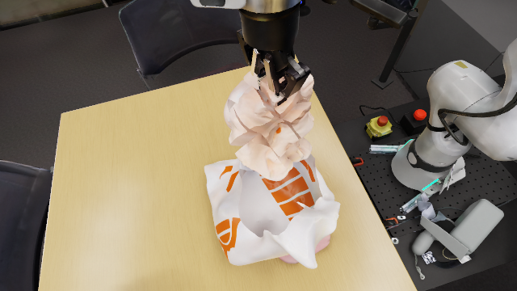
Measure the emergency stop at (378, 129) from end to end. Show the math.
True size ≈ 8.2 cm
Edges: (374, 118), (382, 138)
Size in pixels = √((382 − 374)² + (138 − 118)²) = 22 px
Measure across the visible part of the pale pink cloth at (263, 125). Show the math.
True size ≈ 16.1 cm
Edges: (227, 124), (311, 128)
Size in pixels = √((311 − 227)² + (128 − 124)²) = 84 px
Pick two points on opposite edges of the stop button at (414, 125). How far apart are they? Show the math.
True size ≈ 8.1 cm
Edges: (410, 112), (417, 133)
Size in pixels = √((417 − 410)² + (133 − 112)²) = 22 px
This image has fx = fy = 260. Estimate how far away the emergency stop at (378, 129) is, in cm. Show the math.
Depth = focal length × true size / size in pixels = 260 × 8.2 / 22 = 96.9 cm
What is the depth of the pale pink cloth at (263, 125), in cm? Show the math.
Depth = focal length × true size / size in pixels = 260 × 16.1 / 84 = 49.8 cm
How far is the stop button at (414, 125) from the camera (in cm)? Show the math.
Depth = focal length × true size / size in pixels = 260 × 8.1 / 22 = 95.7 cm
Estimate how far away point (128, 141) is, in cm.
89.5
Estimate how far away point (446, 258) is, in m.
0.773
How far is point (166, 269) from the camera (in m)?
0.686
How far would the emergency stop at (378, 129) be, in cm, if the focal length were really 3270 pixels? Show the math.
Depth = focal length × true size / size in pixels = 3270 × 8.2 / 22 = 1218.8 cm
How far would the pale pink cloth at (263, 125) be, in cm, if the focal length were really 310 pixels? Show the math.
Depth = focal length × true size / size in pixels = 310 × 16.1 / 84 = 59.4 cm
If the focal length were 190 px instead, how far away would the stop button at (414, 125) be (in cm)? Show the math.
Depth = focal length × true size / size in pixels = 190 × 8.1 / 22 = 70.0 cm
